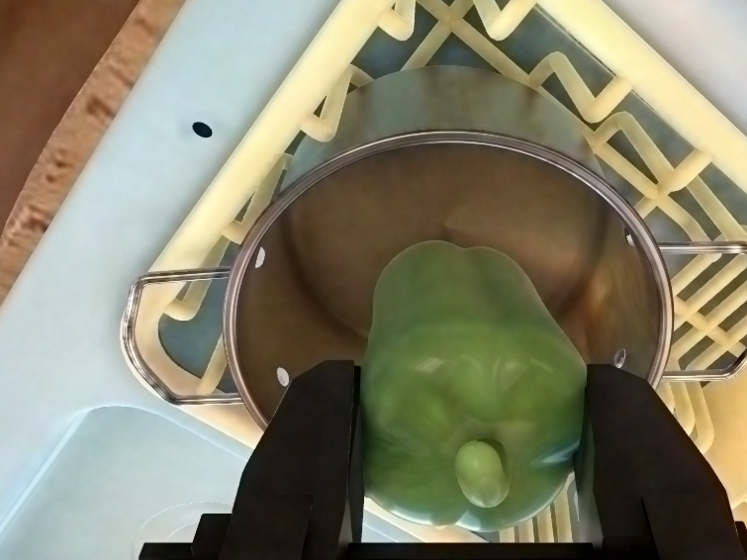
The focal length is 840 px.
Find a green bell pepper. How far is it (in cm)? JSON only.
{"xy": [436, 333], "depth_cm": 14.4}
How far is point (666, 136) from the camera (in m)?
0.235
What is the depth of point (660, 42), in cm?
16.9
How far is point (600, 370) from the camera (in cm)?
15.4
